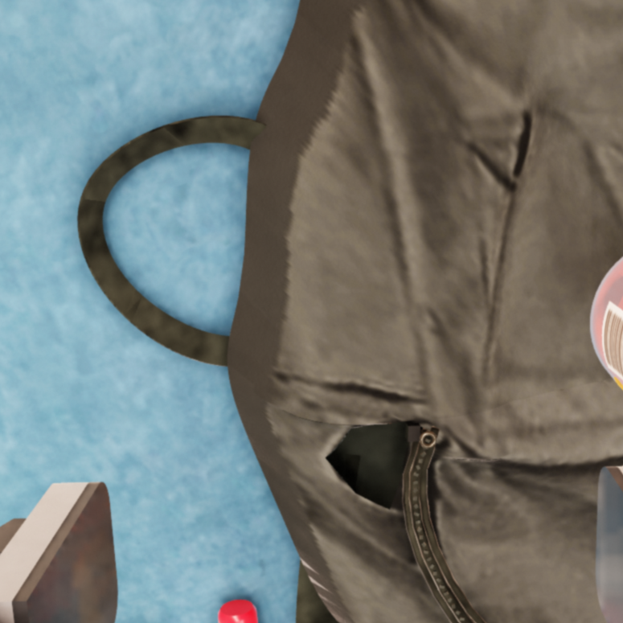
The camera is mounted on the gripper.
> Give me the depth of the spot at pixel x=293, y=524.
55.7 cm.
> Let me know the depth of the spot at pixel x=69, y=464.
57.5 cm.
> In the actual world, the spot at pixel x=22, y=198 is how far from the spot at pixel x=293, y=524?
22.0 cm.
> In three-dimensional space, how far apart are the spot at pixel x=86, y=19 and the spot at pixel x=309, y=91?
11.9 cm.
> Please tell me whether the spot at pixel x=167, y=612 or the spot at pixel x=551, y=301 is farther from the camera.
The spot at pixel x=167, y=612.
